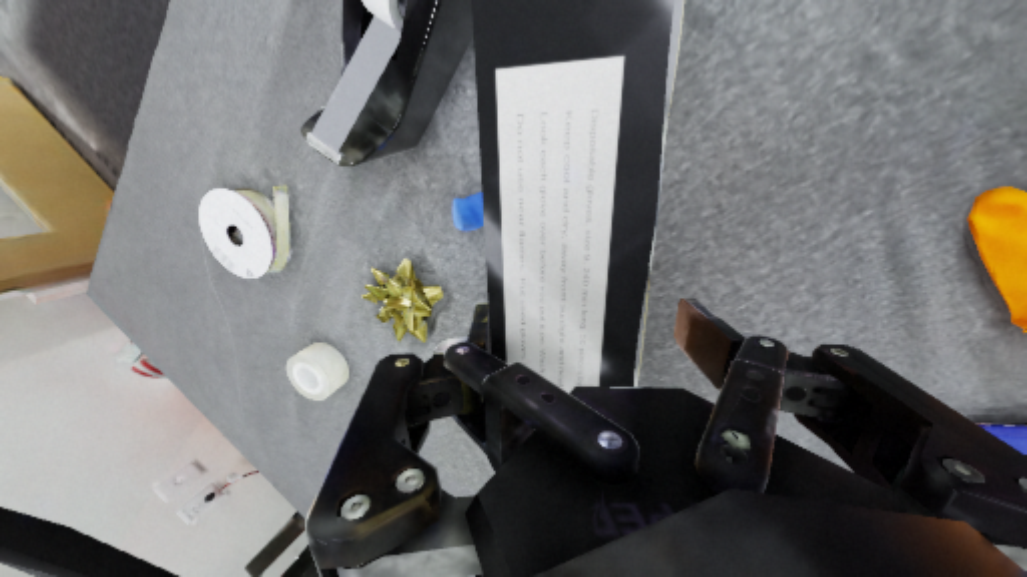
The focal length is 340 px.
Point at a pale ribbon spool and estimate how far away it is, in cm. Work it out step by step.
Pixel: (229, 231)
Endpoints: (244, 188), (247, 278)
Apparent size = sqrt((247 - 244)^2 + (278 - 188)^2) = 90 px
Actual size ≈ 8.2 cm
Distance = focal length * actual size / apparent size = 340 * 8.2 / 90 = 31.0 cm
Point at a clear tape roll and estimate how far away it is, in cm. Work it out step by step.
Pixel: (329, 369)
Endpoints: (294, 387), (340, 353)
Apparent size = sqrt((340 - 294)^2 + (387 - 353)^2) = 57 px
Actual size ≈ 5.9 cm
Distance = focal length * actual size / apparent size = 340 * 5.9 / 57 = 35.2 cm
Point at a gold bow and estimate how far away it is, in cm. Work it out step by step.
Pixel: (412, 309)
Endpoints: (382, 322), (419, 280)
Apparent size = sqrt((419 - 382)^2 + (322 - 280)^2) = 56 px
Actual size ≈ 4.6 cm
Distance = focal length * actual size / apparent size = 340 * 4.6 / 56 = 27.9 cm
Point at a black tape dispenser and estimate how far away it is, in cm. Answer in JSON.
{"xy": [398, 113], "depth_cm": 20.5}
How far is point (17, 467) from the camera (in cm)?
102.6
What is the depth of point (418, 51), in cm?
18.2
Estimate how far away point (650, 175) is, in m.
0.098
